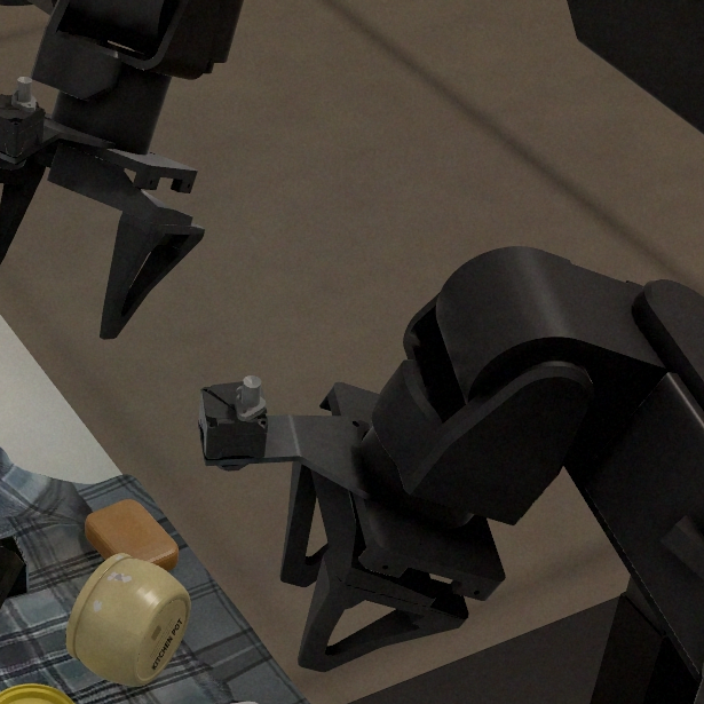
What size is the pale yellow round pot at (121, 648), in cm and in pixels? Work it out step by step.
Real span ≈ 7.4 cm
Edges: (100, 676), (156, 565)
Span in the image = sqrt((156 - 100)^2 + (676 - 565)^2) = 124 px
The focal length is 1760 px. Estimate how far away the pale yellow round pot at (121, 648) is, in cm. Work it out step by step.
Distance from the camera = focal length * real span / span in the image = 1760 * 7.4 / 124 = 105.0 cm
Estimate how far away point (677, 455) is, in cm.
67.1
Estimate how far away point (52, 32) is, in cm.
94.9
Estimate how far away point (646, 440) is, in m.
0.685
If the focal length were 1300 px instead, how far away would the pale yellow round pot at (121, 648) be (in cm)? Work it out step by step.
Distance from the camera = focal length * real span / span in the image = 1300 * 7.4 / 124 = 77.6 cm
